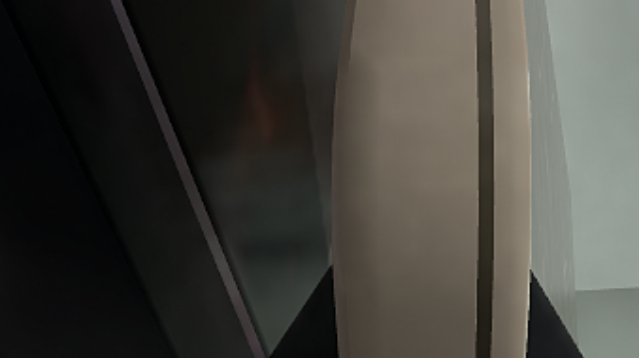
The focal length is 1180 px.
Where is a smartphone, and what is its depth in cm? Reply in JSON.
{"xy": [440, 136], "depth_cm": 6.3}
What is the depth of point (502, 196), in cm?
6.3
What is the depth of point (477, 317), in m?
0.065
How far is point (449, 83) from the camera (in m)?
0.064
